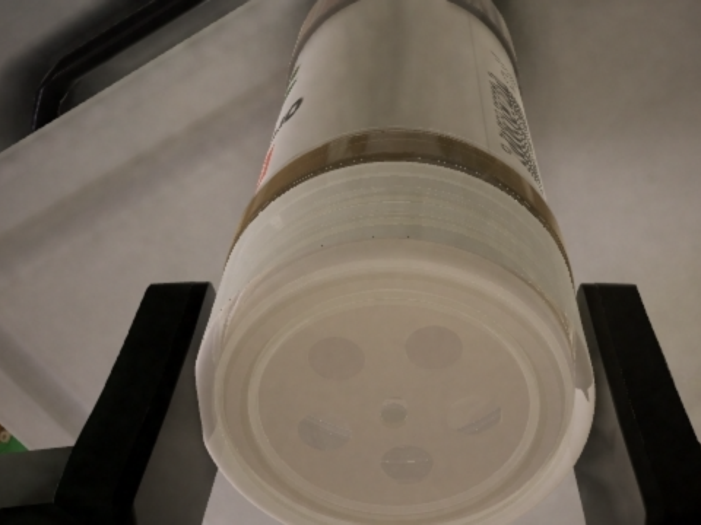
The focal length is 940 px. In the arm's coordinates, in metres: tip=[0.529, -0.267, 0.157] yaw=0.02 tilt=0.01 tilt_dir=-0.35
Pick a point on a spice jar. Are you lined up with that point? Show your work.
Spice jar: at (408, 51)
Spot straight below the gripper: (393, 113)
Gap right in the image ≈ 0.001 m
Gap up in the image ≈ 0.022 m
Image right, in the arm's axes = (cos(yaw), sin(yaw)) = (cos(0.02), sin(0.02)) = (1.000, 0.020)
Image up, in the arm's axes = (-sin(yaw), cos(yaw)) = (-0.020, 1.000)
Move = gap right × image right + gap up × image up = 0.001 × (1.000, 0.020) + 0.022 × (-0.020, 1.000) = (0.001, 0.022) m
New position = tip + move = (0.529, -0.267) + (0.001, 0.022) = (0.530, -0.245) m
Length of the move = √(0.001² + 0.022²) = 0.022 m
Lined up (within 0.02 m)? 0.022 ≥ 0.02, so no
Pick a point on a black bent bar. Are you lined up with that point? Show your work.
Black bent bar: at (53, 85)
Spot straight below the gripper: (393, 113)
Gap right in the image ≈ -0.086 m
Gap up in the image ≈ -0.020 m, after correcting for the viewing angle (in raw pixels, the point is above the landing spot)
Image right, in the arm's axes = (cos(yaw), sin(yaw)) = (cos(0.02), sin(0.02)) = (1.000, 0.020)
Image up, in the arm's axes = (-sin(yaw), cos(yaw)) = (-0.020, 1.000)
Move = gap right × image right + gap up × image up = -0.086 × (1.000, 0.020) + (-0.020) × (-0.020, 1.000) = (-0.086, -0.022) m
New position = tip + move = (0.529, -0.267) + (-0.086, -0.022) = (0.443, -0.289) m
Length of the move = √((-0.086)² + (-0.022)²) = 0.089 m
Lined up (within 0.02 m)? 0.089 ≥ 0.02, so no
